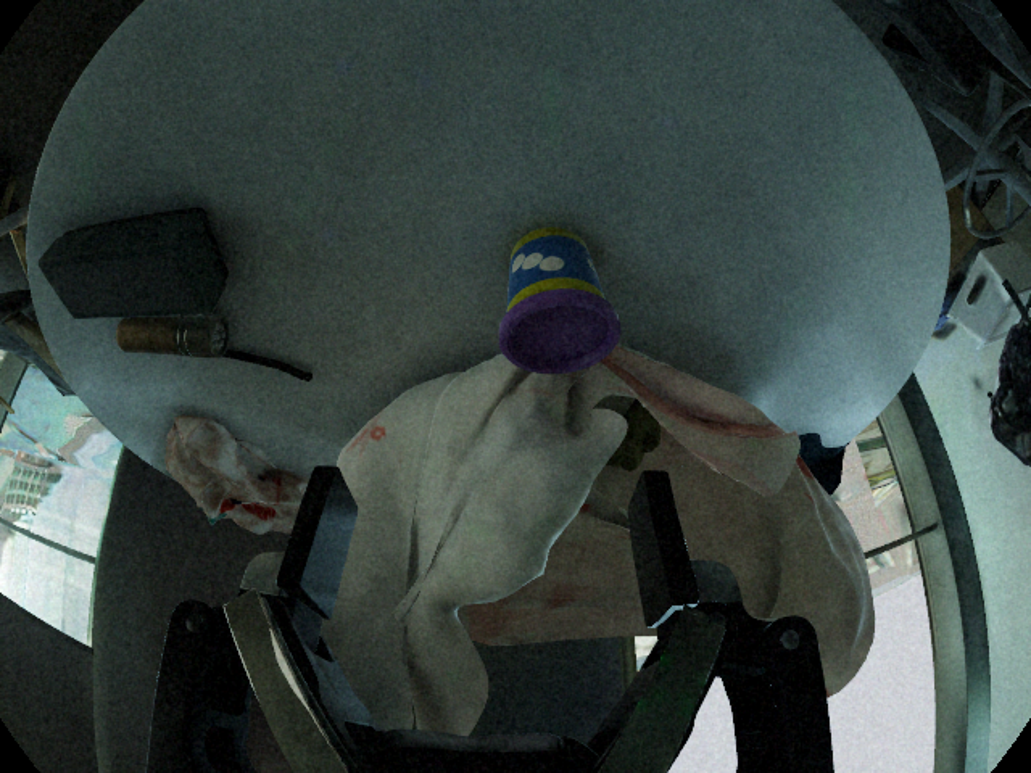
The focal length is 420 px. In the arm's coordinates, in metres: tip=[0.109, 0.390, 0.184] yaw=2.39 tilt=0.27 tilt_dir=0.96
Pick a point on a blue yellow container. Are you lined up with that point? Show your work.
Blue yellow container: at (571, 268)
Spot straight below the gripper: (488, 216)
Gap right in the picture ≈ 0.034 m
Gap up in the picture ≈ -0.005 m
Picture right, in the arm's axes = (cos(yaw), sin(yaw)) = (cos(2.39), sin(2.39)) = (-0.731, 0.683)
Picture up, in the arm's axes = (-sin(yaw), cos(yaw)) = (-0.683, -0.731)
Move = gap right × picture right + gap up × picture up = 0.034 × (-0.731, 0.683) + (-0.005) × (-0.683, -0.731) = (-0.021, 0.027) m
Target = tip + move = (0.109, 0.390) + (-0.021, 0.027) = (0.088, 0.417) m
Length of the move = √((-0.021)² + 0.027²) = 0.034 m
Lined up (within 0.02 m)? 0.034 ≥ 0.02, so no
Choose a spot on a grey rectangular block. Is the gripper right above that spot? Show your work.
Grey rectangular block: at (103, 284)
Spot straight below the gripper: (488, 216)
Gap right in the picture ≈ -0.208 m
Gap up in the picture ≈ 0.019 m, ignoring height (the point only appears below the landing spot because of the viewpoint)
Picture right, in the arm's axes = (cos(yaw), sin(yaw)) = (cos(2.39), sin(2.39)) = (-0.731, 0.683)
Picture up, in the arm's axes = (-sin(yaw), cos(yaw)) = (-0.683, -0.731)
Move = gap right × picture right + gap up × picture up = -0.208 × (-0.731, 0.683) + 0.019 × (-0.683, -0.731) = (0.139, -0.156) m
Target = tip + move = (0.109, 0.390) + (0.139, -0.156) = (0.248, 0.234) m
Length of the move = √(0.139² + (-0.156)²) = 0.209 m
Lined up (within 0.02 m)? 0.209 ≥ 0.02, so no
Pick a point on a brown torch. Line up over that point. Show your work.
Brown torch: at (171, 334)
Spot straight below the gripper: (488, 216)
Gap right in the picture ≈ -0.200 m
Gap up in the picture ≈ -0.039 m
Picture right, in the arm's axes = (cos(yaw), sin(yaw)) = (cos(2.39), sin(2.39)) = (-0.731, 0.683)
Picture up, in the arm's axes = (-sin(yaw), cos(yaw)) = (-0.683, -0.731)
Move = gap right × picture right + gap up × picture up = -0.200 × (-0.731, 0.683) + (-0.039) × (-0.683, -0.731) = (0.173, -0.108) m
Target = tip + move = (0.109, 0.390) + (0.173, -0.108) = (0.282, 0.282) m
Length of the move = √(0.173² + (-0.108)²) = 0.204 m
Lined up before the move (within 0.02 m)? 0.204 ≥ 0.02, so no
